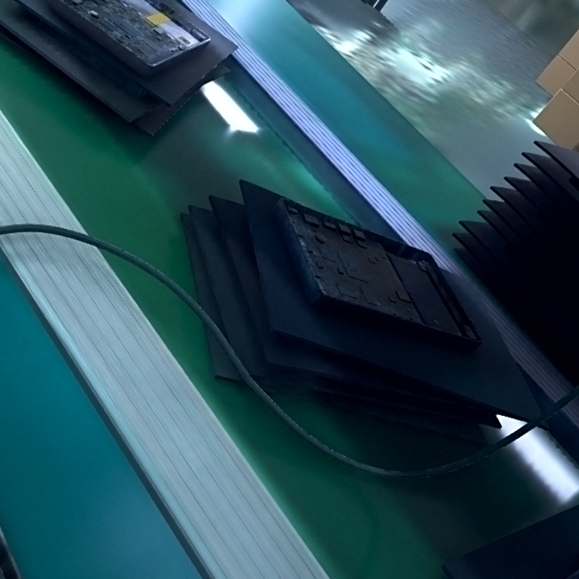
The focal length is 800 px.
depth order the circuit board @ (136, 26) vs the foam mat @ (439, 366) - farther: the circuit board
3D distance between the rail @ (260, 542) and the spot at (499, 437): 0.417 metres
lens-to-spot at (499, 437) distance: 0.866 metres
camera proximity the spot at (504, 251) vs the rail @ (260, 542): the rail @ (260, 542)
